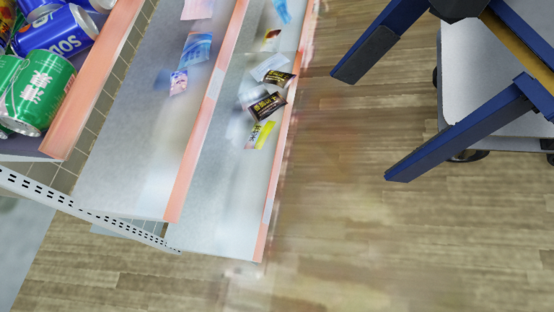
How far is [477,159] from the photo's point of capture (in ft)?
4.00

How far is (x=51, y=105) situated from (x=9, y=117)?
5.1cm

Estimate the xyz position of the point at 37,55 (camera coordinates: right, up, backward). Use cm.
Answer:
(-33.3, 13.9, -47.7)

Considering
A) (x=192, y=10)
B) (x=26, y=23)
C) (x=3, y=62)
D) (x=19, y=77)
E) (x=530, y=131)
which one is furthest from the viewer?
(x=192, y=10)

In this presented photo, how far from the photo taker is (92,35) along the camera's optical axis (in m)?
0.54

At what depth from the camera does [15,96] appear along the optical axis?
45.0 cm

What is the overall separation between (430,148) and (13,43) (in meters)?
0.61

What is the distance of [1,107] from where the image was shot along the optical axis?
44.7cm

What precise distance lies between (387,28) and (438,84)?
1.01 meters

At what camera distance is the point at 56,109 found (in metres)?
0.49

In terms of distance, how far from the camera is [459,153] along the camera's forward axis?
3.831 ft

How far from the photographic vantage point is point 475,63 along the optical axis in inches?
40.85

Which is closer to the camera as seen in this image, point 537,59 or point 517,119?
point 537,59

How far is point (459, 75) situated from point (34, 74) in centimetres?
105.0

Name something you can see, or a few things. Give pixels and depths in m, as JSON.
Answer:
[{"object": "green can", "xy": [30, 94], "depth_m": 0.457}, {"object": "small snack bag", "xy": [177, 82], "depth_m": 0.927}]

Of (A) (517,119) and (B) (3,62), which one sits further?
(A) (517,119)

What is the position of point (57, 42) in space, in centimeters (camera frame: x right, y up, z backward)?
(-33.5, 17.2, -52.5)

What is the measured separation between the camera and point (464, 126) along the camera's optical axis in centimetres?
18.7
